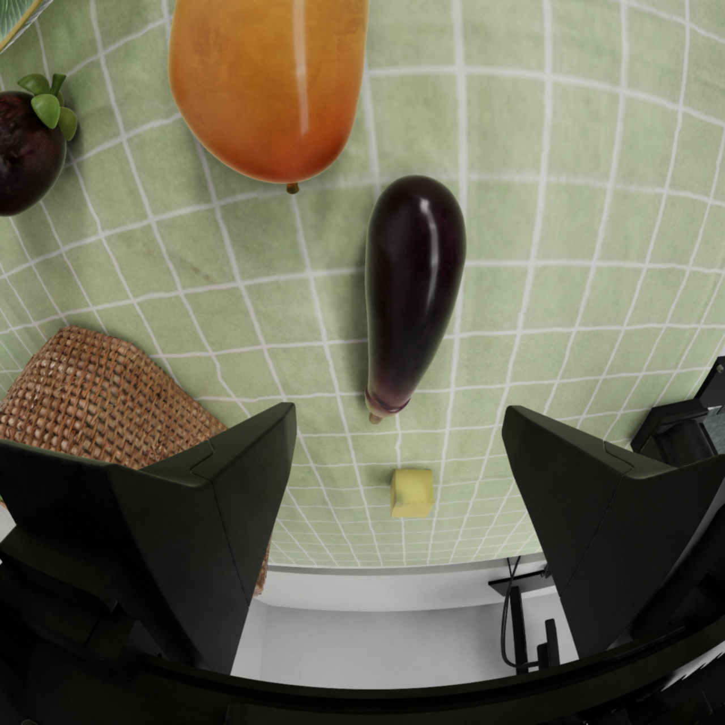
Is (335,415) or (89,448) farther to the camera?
(335,415)

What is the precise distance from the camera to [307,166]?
105 millimetres

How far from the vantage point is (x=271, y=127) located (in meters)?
0.088

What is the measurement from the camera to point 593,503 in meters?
0.061

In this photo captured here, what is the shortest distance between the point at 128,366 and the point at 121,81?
17.1cm

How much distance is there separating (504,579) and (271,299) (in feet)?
2.637

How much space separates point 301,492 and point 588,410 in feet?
0.936

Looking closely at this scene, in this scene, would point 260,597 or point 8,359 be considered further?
point 260,597

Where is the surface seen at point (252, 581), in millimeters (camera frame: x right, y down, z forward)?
(-24, 49, 70)

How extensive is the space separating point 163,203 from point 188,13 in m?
0.108

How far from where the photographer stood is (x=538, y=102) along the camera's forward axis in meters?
0.117

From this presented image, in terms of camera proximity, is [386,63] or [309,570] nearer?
[386,63]

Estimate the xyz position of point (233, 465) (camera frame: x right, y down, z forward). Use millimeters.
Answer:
(-23, 19, 62)

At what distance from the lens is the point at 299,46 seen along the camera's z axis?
71 millimetres

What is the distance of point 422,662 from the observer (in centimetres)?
89.1

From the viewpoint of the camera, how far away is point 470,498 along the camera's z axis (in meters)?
0.368

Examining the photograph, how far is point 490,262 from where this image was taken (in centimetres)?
17.6
